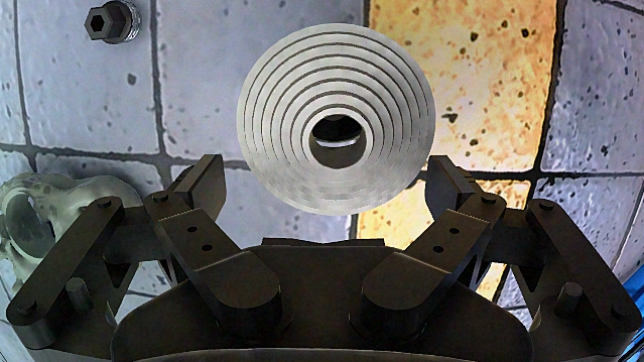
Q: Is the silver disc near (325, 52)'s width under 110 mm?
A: Yep.
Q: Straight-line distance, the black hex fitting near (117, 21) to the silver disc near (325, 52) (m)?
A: About 0.171 m.
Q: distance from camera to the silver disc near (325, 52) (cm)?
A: About 12.1 cm.
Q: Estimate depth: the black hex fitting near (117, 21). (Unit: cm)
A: About 21.0 cm.
